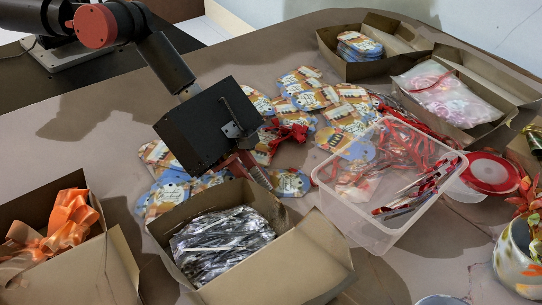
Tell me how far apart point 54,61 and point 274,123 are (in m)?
0.653

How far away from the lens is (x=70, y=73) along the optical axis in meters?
1.092

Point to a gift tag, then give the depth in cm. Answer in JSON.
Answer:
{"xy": [335, 110], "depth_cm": 80.1}

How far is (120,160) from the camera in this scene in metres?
0.719

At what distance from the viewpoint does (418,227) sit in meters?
0.631

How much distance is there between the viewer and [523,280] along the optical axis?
1.734 ft

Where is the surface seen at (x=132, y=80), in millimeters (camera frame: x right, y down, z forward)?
(-270, -139, 883)

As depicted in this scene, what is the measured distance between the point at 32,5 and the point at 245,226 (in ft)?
1.346

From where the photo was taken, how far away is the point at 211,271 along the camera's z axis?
1.856 feet

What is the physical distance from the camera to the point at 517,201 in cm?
55.9

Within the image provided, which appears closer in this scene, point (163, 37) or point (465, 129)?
point (163, 37)

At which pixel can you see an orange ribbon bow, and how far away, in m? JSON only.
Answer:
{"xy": [63, 217], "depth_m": 0.562}

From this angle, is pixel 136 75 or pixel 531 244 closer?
pixel 531 244

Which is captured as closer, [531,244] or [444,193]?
[531,244]

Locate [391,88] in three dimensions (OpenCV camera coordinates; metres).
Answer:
(0.226, -0.121, 0.852)

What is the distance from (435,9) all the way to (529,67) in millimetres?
252

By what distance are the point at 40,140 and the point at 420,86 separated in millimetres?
660

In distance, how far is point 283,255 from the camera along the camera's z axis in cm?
53.2

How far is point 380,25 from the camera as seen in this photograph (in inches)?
39.56
